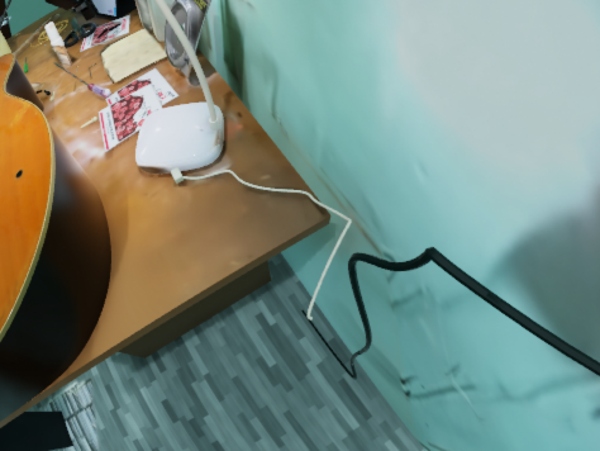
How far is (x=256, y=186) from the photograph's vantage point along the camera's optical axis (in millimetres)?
349

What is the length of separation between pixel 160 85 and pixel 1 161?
0.854 feet

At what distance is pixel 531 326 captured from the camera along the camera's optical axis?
11.3cm

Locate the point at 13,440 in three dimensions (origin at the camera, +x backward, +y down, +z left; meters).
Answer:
(-0.463, 0.488, 0.719)

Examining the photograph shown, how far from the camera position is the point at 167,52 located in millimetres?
427

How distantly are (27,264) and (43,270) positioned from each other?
1.6cm

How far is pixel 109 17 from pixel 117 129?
0.423 metres

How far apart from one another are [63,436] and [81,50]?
100.4cm

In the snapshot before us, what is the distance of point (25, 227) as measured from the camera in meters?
0.200

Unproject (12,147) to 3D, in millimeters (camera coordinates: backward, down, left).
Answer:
(-239, -84, 291)

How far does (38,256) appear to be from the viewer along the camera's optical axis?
0.635 feet

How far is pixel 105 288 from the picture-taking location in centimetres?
29.4

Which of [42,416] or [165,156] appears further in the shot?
[42,416]

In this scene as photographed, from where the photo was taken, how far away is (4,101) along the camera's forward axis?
276 mm

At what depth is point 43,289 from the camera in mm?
202

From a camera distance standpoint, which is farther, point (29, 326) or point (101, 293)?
point (101, 293)

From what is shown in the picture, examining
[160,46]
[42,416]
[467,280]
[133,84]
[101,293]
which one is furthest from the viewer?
[42,416]
